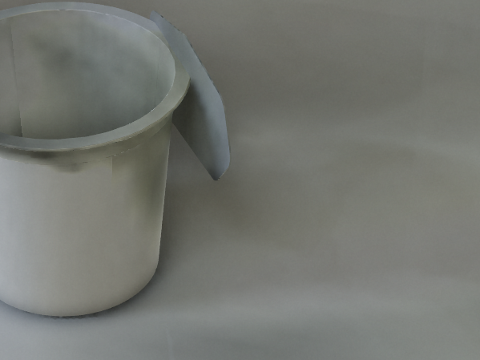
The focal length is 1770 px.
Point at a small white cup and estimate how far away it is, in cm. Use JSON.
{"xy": [81, 131], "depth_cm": 36.7}
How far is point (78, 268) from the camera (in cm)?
34.0
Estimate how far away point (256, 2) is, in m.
0.443
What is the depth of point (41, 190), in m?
0.326
